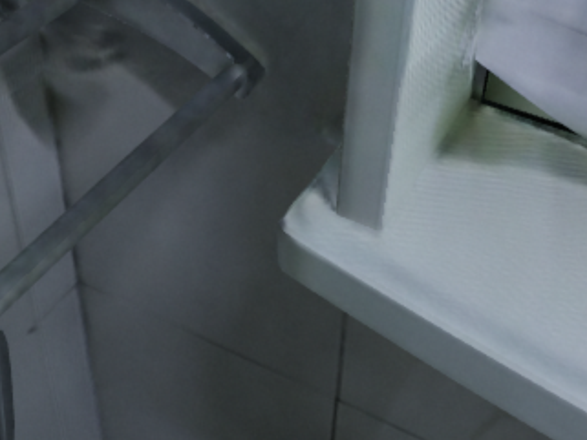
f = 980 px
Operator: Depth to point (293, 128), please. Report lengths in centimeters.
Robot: 45.6 centimeters
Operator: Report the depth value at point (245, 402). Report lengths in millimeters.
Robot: 626 millimeters
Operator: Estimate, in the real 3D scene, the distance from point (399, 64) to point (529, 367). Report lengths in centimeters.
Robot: 9.7 centimeters
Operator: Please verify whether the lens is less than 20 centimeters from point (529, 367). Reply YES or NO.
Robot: NO
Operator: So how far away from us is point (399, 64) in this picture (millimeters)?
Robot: 285 millimeters
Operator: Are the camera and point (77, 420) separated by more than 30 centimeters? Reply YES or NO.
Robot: YES
